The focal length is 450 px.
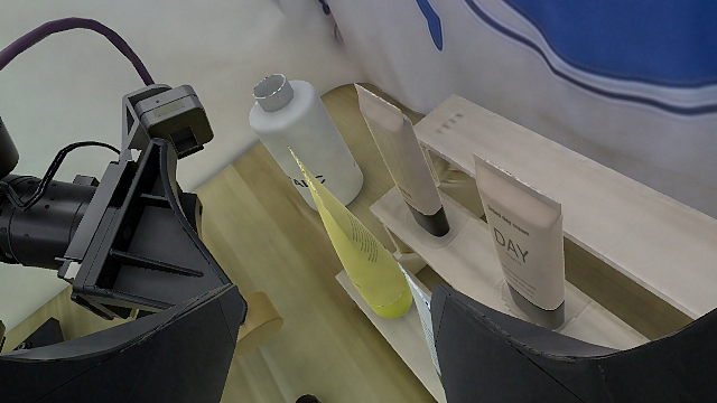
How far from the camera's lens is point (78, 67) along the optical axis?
18.50 inches

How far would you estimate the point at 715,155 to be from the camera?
25.2 centimetres

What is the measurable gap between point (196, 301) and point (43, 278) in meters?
0.58

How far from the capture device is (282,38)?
1.836ft

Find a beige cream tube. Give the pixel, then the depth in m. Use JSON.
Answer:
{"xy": [517, 222], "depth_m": 0.185}

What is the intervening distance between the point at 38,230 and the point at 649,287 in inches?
13.04

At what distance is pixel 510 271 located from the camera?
0.23m

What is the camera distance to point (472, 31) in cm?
33.3

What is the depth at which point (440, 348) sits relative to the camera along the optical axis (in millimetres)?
127

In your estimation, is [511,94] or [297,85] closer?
[511,94]

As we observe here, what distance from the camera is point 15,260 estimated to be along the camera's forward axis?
288 millimetres

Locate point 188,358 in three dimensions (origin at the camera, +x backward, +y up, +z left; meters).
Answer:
(-0.101, -0.035, 0.038)

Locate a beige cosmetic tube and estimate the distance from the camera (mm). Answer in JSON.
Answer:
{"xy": [410, 179], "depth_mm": 270}

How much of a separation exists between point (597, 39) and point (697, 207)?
13.2 cm

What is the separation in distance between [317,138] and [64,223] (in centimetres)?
21.4

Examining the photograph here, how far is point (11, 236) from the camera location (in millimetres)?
267

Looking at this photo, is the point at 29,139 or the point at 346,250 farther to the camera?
the point at 29,139

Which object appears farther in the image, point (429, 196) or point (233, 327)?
point (429, 196)

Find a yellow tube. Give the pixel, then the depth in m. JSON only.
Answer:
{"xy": [390, 292], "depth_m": 0.308}

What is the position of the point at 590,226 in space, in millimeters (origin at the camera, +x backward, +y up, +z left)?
(-240, -13, -123)
